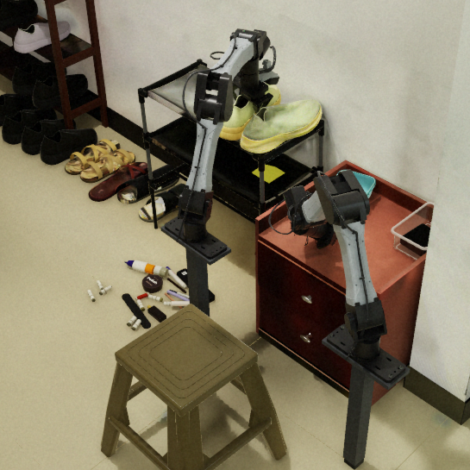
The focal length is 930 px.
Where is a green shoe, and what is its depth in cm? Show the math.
Pixel: (283, 118)
Endpoints: (271, 106), (287, 140)
Span in the image = √((287 - 271)² + (140 - 106)²) = 38 px
Physical span ≈ 11.2 cm
Depth = focal length × physical span / span in the image = 930 × 11.2 / 38 = 274.1 cm
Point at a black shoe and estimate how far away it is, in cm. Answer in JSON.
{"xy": [1, 18], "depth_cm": 371.9}
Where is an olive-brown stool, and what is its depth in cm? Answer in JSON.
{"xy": [202, 352], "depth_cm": 232.8}
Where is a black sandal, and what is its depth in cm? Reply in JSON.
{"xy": [141, 188], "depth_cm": 343.0}
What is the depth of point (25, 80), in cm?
376.3
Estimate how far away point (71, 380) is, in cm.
279.1
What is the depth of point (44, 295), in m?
3.082
